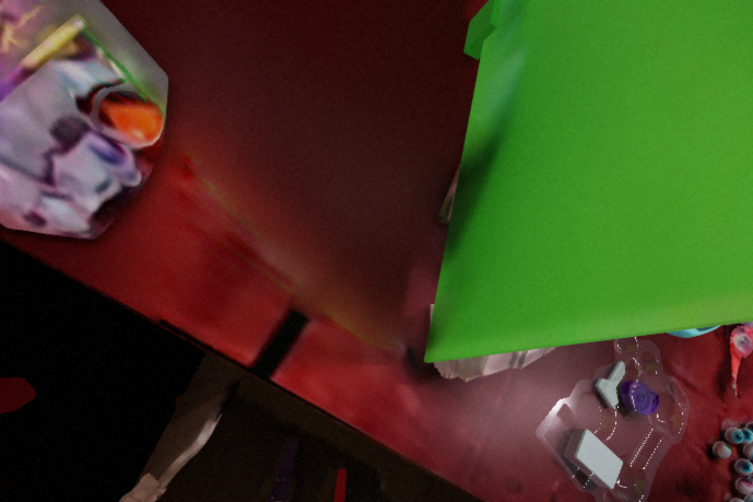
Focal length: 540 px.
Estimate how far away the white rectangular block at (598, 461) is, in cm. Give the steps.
Real size ≈ 5.8 cm
Opposite edges: (572, 438), (617, 478)
Apparent size = √((617 − 572)² + (478 − 438)²) = 60 px
Depth = focal length × real size / apparent size = 540 × 5.8 / 60 = 52.2 cm
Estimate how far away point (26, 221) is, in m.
0.358
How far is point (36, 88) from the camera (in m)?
0.369
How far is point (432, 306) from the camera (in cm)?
48.9
